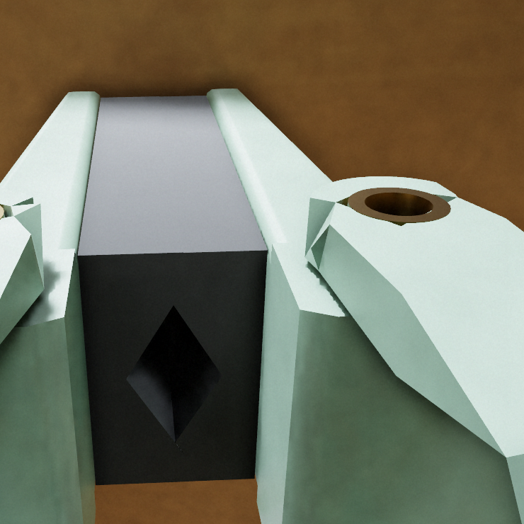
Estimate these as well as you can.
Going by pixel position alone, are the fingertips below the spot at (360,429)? no
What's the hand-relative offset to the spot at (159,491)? right by 0.1 cm, down by 8.3 cm, forward by 3.2 cm
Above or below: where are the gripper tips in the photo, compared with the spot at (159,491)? above
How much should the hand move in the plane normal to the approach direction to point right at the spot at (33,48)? left by 1.6 cm, up by 1.6 cm
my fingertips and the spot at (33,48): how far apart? 2.3 cm
